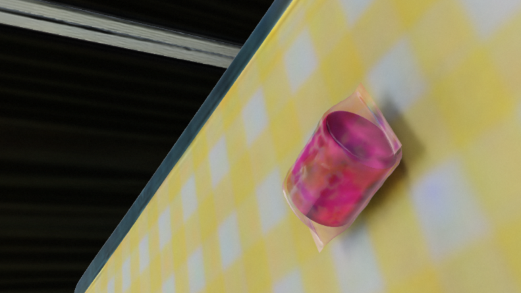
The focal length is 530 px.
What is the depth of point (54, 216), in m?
0.90
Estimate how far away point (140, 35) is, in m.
0.92
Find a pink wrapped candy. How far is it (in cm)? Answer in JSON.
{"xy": [324, 198], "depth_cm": 19.6}
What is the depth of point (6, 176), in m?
0.86
